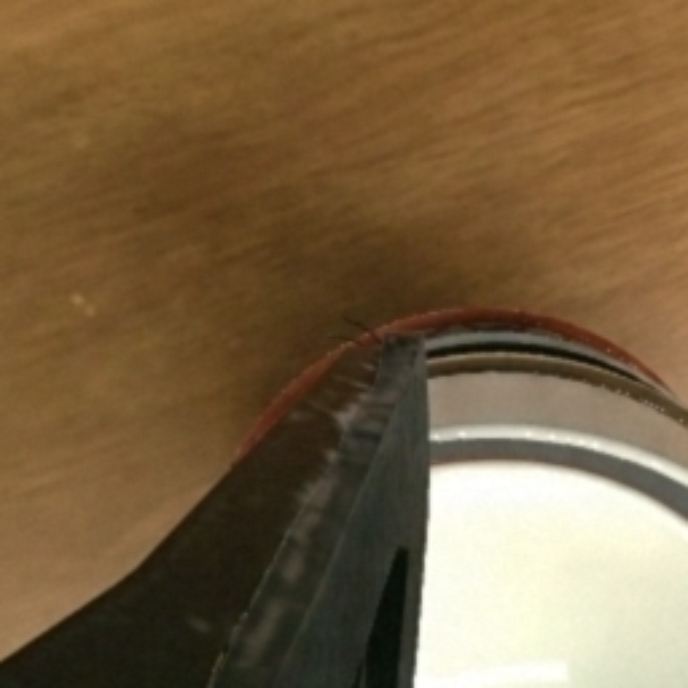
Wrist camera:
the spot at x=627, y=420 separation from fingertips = 4.4 inches
